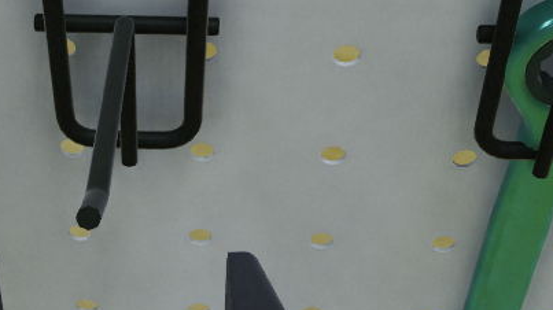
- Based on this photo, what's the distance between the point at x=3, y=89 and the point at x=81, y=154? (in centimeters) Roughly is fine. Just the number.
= 2
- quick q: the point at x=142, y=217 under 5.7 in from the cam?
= nope
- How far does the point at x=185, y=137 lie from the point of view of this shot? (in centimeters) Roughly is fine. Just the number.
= 21
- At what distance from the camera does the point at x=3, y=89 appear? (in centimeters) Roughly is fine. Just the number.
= 21
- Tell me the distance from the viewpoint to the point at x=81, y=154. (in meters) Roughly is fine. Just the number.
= 0.22
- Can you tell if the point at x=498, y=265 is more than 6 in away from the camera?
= yep
